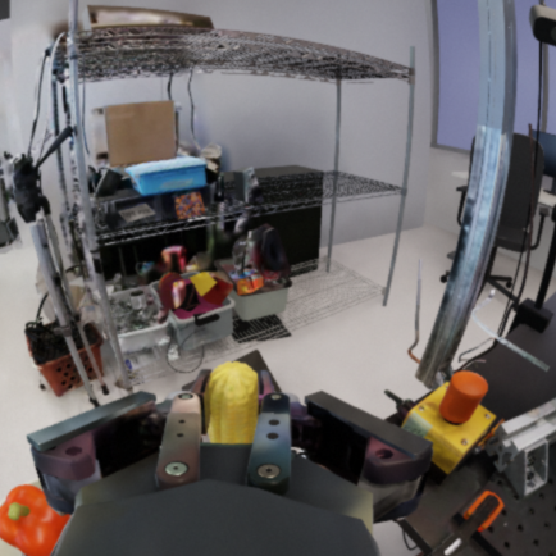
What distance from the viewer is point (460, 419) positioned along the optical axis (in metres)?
0.259

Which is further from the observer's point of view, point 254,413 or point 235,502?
point 254,413

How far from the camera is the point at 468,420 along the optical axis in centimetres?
27.0

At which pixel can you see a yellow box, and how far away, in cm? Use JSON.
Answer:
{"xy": [454, 413], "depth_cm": 26.0}

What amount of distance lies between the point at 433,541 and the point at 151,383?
52.75 inches

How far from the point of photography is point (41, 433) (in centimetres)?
8.1

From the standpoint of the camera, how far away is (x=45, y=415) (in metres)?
1.069

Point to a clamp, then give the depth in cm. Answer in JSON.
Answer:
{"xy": [450, 546], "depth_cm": 17.0}

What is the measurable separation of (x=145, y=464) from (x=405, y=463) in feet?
0.262

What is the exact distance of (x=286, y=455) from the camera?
0.283ft

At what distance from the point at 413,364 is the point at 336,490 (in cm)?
158.8

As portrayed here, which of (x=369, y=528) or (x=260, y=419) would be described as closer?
(x=369, y=528)

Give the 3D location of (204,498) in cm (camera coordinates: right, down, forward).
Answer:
(-1.0, 3.4, 4.2)

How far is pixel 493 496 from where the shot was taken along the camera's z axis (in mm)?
217

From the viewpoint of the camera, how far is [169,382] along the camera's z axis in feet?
4.430

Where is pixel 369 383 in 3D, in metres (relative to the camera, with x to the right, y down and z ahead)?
(0.410, 0.466, 1.384)

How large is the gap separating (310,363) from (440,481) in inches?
49.78

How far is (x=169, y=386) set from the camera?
1330 mm

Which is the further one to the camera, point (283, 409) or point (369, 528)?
point (283, 409)
